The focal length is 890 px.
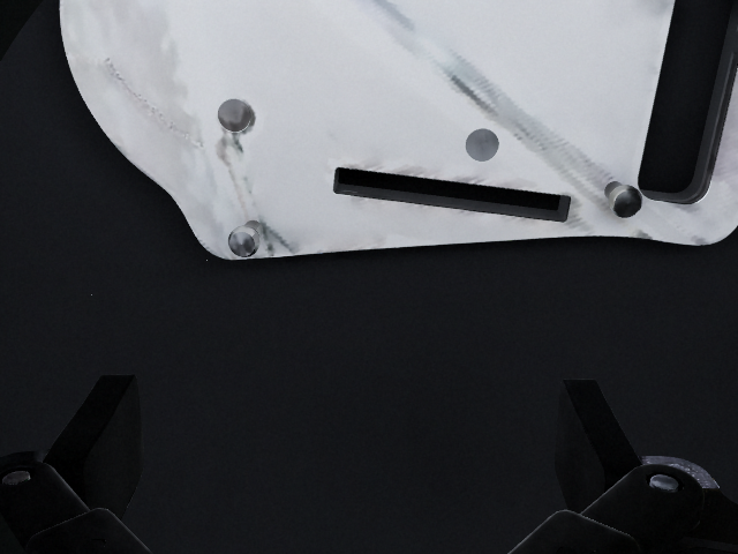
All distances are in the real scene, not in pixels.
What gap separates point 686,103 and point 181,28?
0.205m

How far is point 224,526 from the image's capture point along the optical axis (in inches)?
17.01

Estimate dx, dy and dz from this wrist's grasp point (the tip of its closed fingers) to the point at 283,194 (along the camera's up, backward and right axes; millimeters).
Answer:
(58, -167, -31)

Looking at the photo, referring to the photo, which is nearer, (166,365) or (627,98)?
(627,98)

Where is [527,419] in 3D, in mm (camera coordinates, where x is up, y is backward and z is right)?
(-65, -407, 73)

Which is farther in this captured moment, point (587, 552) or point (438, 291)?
point (438, 291)

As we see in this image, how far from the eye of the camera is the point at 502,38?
13.33 inches

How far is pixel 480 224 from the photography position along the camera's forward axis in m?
0.360

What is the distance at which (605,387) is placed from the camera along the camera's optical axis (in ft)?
1.315

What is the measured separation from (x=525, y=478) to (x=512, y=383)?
0.049 meters

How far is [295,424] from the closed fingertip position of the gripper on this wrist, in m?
0.227

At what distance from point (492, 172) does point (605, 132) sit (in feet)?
0.152

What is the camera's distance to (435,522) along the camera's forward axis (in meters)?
0.425

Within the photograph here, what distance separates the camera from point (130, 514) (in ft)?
1.420

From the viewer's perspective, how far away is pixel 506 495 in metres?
0.419

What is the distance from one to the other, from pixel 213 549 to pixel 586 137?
264 millimetres

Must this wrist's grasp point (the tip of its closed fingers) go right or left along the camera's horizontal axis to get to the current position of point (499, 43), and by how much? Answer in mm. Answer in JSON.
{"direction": "right", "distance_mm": 54}

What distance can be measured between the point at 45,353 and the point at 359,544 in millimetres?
174

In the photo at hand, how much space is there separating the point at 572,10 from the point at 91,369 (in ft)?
0.861

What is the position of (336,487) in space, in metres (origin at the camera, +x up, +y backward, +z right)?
(-0.100, -0.423, -0.016)

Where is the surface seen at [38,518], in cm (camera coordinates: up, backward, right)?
(-3.4, -12.5, -4.6)

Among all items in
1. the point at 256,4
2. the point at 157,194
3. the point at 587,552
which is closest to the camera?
the point at 587,552

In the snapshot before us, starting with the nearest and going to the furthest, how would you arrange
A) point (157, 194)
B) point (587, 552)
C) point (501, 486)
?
point (587, 552) → point (157, 194) → point (501, 486)

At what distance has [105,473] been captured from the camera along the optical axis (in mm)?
156

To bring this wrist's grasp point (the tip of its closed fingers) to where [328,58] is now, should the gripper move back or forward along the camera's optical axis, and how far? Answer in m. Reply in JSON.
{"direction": "forward", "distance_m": 0.150}

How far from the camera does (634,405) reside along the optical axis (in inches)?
15.85

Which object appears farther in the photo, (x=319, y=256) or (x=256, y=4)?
(x=319, y=256)
